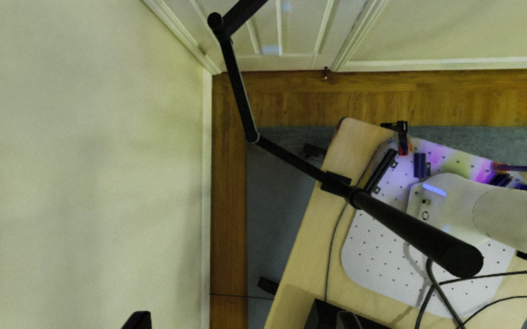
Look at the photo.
Up-down offset from the TCP line to the spot at <427, 227>, per the wrist camera, in millimetres? Use a full sentence.
Seen from the wrist camera, the spot at <427, 227> sits off the gripper axis vertically, at 1mm up.
Could you work out how far sideways the hand must move to line up with the spot at <427, 227>, in millimetres? Use a full sentence.
Seen from the wrist camera, the spot at <427, 227> is offset from the fingertips by 173mm to the right.
lateral delta fingertips to the spot at <347, 199>
Give it in millimetres. Use a full sentence.
Centering the tool tip on the spot at <347, 199> calls for a sideways translation of 179mm to the right.
How far is the spot at <354, 206> laterally from where the fingertips are, in millimetres? Use a full sentence.
The arm's lateral step to align the jaws with the spot at <354, 206> is 187mm to the right.
Determine the axial distance between the fingertips and the spot at <347, 199>. Give it in millimetres. Use a full sentence.
In the pointing direction, the distance still to close between the jaws and the spot at <347, 199> is 287mm.
